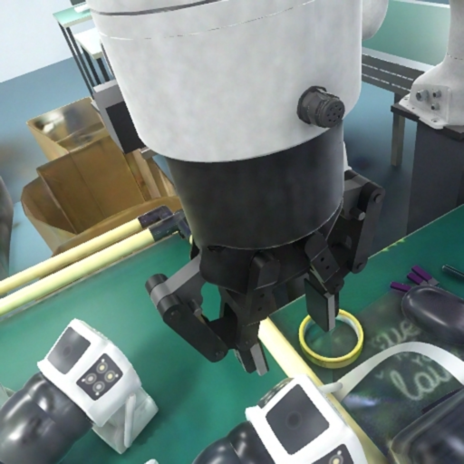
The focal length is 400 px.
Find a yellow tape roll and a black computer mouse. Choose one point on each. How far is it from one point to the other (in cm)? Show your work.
Yellow tape roll: pixel (349, 319), depth ~ 58.2 cm
Black computer mouse: pixel (424, 304), depth ~ 54.8 cm
Offset across the image ~ 9.6 cm
Depth offset = 58.2 - 54.8 = 3.4 cm
Distance = sqrt(offset across the image**2 + depth offset**2) = sqrt(9.6**2 + 3.4**2) = 10.2 cm
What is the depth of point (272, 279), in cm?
19.6
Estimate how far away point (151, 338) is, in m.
0.606
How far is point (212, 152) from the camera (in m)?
0.128
